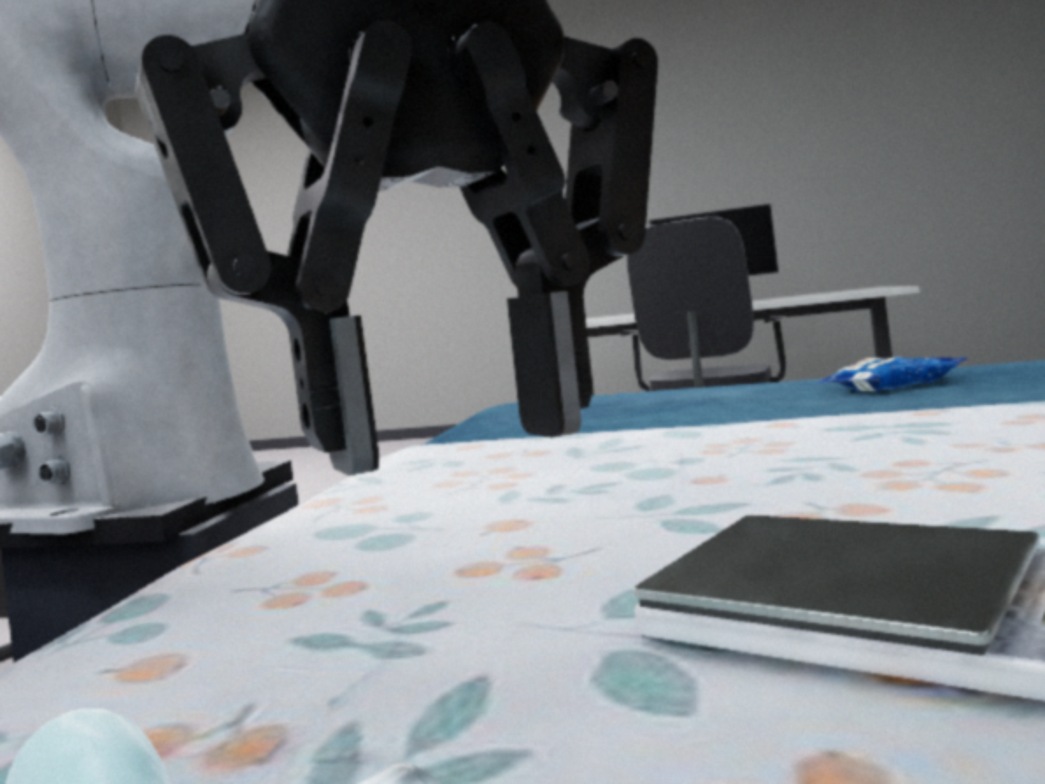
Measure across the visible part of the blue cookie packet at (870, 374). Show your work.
True size: about 10.6 cm
Edges: (826, 377), (951, 369)
Size in the image = sqrt((951 - 826)^2 + (377 - 369)^2) = 125 px
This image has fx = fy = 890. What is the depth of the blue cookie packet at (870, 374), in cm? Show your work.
Distance from the camera = focal length * true size / size in the image = 890 * 10.6 / 125 = 75.5 cm
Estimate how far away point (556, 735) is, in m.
0.225
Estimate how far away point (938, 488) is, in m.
0.423
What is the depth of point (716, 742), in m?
0.212
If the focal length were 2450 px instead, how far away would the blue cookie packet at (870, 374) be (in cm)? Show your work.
Distance from the camera = focal length * true size / size in the image = 2450 * 10.6 / 125 = 207.8 cm
